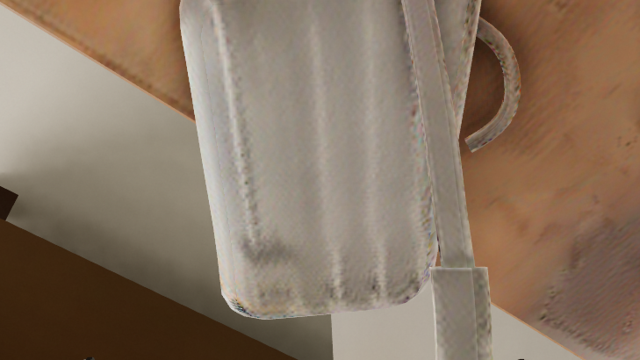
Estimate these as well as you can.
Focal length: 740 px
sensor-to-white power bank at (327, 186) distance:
17.6 cm.
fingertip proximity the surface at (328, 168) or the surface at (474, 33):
The surface at (328, 168).
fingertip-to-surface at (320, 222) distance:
3.5 cm.
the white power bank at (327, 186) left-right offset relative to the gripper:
0.5 cm right.
